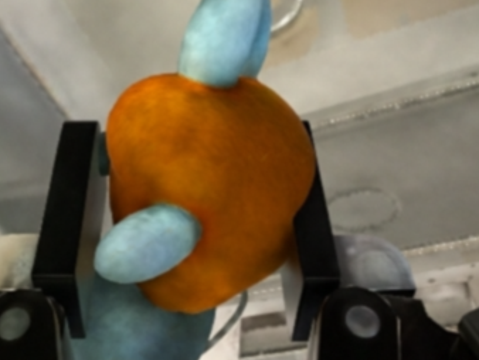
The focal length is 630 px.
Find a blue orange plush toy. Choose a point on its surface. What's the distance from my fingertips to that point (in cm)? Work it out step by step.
Where the fingertips would meet: at (188, 140), depth ≈ 13.2 cm
Blue orange plush toy: at (184, 218), depth ≈ 9.7 cm
Forward = object depth - fingertip depth = 9.7 - 13.2 = -3.5 cm
Right of the fingertips ≈ -0.1 cm
Down from the fingertips ≈ 1.0 cm
Distance = sqrt(forward^2 + right^2 + down^2) = sqrt((-3.5)^2 + (-0.1)^2 + 1.0^2) = 3.6 cm
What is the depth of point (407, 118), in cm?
26.3
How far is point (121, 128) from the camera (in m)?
0.102
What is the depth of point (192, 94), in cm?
10.4
